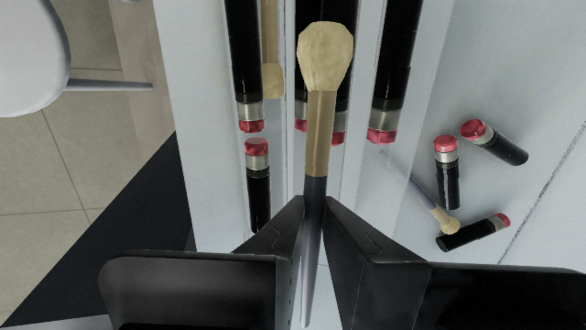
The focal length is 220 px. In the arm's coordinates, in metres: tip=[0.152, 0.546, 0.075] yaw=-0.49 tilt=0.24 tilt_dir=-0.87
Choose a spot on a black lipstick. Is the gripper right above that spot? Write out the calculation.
Black lipstick: pixel (244, 30)
Going straight down, the gripper lands at: (293, 169)
Gap right in the image ~ -0.027 m
Gap up in the image ~ 0.078 m
Image right, in the arm's axes = (cos(yaw), sin(yaw)) = (cos(-0.49), sin(-0.49)) = (0.882, -0.471)
Image up, in the arm's axes = (-sin(yaw), cos(yaw)) = (0.471, 0.882)
Move = gap right * image right + gap up * image up = -0.027 * (0.882, -0.471) + 0.078 * (0.471, 0.882) = (0.013, 0.082) m
Target = tip + move = (0.152, 0.546) + (0.013, 0.082) = (0.165, 0.628) m
Length of the move = sqrt(0.013**2 + 0.082**2) = 0.083 m
Lined up (within 0.02 m)? 0.083 >= 0.02, so no
